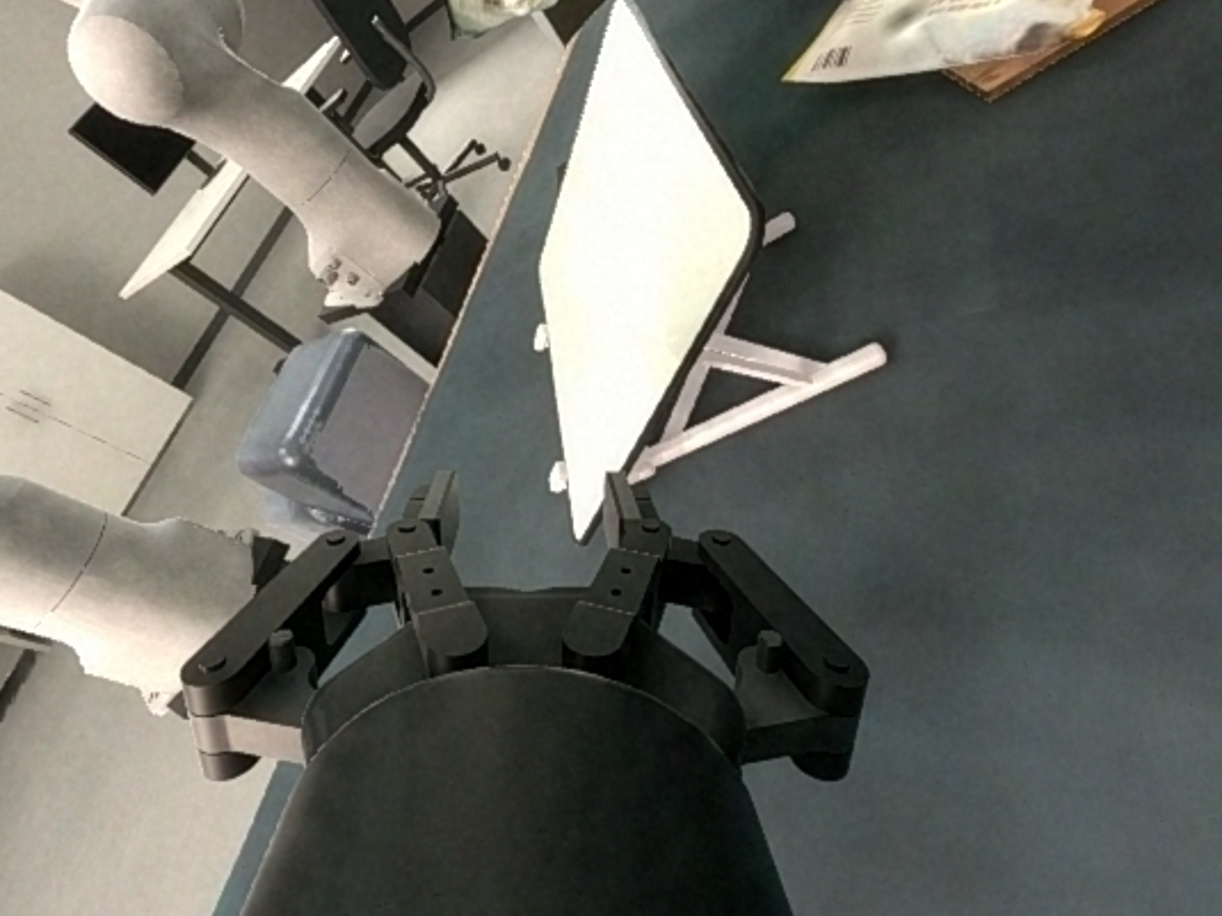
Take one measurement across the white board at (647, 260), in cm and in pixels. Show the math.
Actual size ≈ 24.0 cm
Endpoints: (571, 527), (695, 98)
Size in pixels = √((695 − 571)² + (527 − 98)²) = 447 px
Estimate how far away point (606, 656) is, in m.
0.112
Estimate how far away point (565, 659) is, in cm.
11.6
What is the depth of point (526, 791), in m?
0.067
